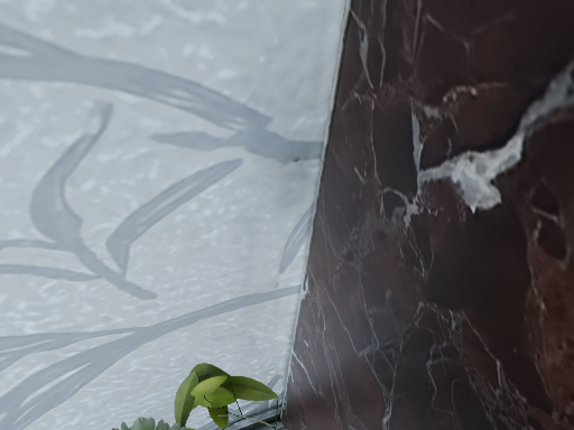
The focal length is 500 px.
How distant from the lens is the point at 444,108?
0.176 meters

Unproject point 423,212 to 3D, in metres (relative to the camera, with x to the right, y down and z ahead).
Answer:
(0.056, -0.001, 0.209)

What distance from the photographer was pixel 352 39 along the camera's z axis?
22.5 centimetres

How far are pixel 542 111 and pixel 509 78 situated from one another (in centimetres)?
1.5

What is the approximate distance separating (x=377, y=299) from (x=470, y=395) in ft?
0.257

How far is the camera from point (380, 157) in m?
0.231

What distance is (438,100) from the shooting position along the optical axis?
0.585 feet

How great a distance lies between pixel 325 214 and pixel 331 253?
0.093 feet

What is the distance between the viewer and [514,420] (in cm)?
18.7

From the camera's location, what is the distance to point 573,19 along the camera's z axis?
0.120 meters

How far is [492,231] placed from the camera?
170 mm

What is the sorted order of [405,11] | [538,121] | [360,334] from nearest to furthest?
[538,121]
[405,11]
[360,334]

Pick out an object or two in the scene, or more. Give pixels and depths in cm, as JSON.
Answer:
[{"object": "potted plant", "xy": [225, 391], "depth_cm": 28.9}]

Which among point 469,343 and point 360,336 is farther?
point 360,336

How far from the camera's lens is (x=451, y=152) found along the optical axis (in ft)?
0.589

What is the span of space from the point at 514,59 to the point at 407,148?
6.9cm

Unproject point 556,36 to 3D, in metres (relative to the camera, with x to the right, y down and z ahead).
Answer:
(0.067, -0.045, 0.126)
